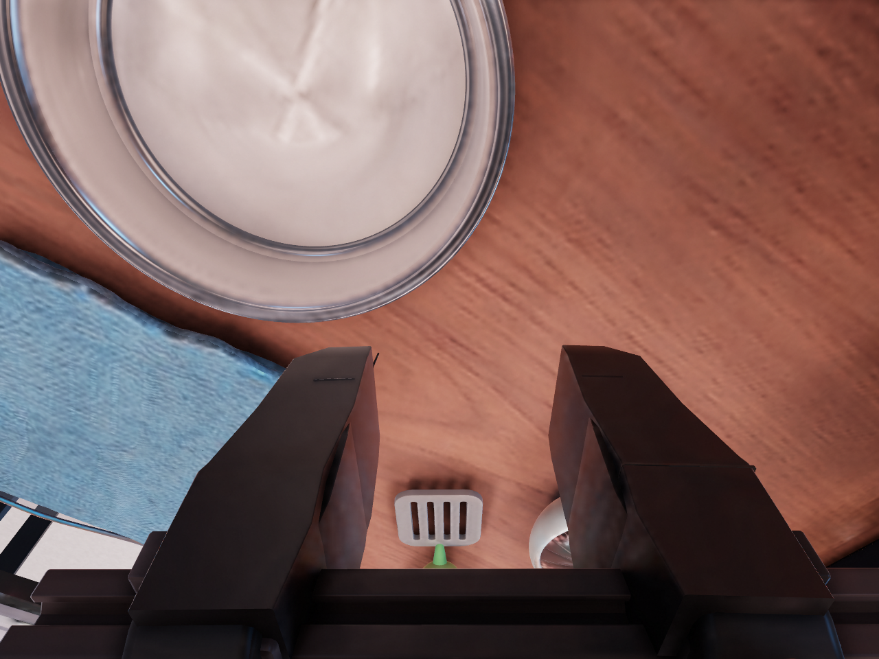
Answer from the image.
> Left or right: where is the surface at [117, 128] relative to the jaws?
left
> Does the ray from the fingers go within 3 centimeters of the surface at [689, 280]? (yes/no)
no
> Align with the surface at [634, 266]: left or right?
right
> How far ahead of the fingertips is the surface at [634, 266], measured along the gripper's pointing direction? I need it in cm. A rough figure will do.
6 centimeters
